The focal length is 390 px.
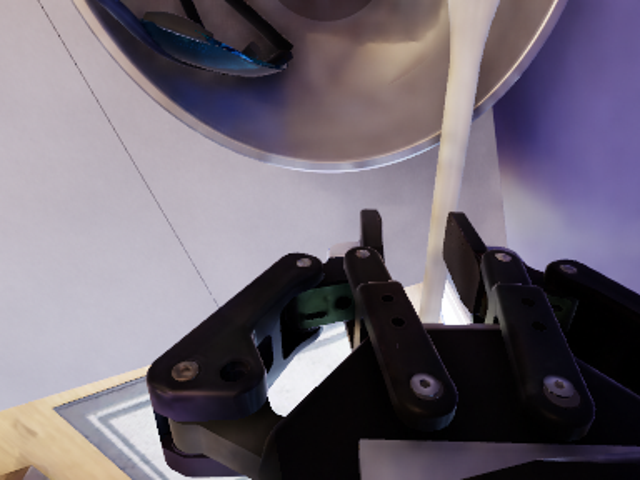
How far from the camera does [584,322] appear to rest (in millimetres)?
115

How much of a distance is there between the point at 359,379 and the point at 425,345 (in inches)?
0.61

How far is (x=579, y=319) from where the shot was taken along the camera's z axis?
120 mm

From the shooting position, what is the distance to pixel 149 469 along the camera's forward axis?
1.563m

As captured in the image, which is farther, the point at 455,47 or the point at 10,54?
the point at 10,54

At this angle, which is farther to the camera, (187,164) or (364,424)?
(187,164)

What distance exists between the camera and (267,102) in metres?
0.202

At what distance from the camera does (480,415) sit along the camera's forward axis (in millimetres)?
72

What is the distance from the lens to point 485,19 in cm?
14.3

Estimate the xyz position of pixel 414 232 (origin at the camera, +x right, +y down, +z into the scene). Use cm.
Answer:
(6.9, -0.5, 27.9)

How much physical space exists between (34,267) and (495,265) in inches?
11.66

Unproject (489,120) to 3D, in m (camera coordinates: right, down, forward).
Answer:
(0.109, -0.076, 0.243)

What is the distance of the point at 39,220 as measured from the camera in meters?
0.268

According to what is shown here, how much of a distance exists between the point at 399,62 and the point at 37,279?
0.275 metres

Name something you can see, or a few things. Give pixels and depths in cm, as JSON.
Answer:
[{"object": "wooden spoon", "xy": [464, 14], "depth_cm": 14.2}]

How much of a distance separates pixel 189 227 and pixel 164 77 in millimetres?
123

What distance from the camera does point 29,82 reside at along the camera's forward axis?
230 mm

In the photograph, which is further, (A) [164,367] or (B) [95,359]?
(B) [95,359]
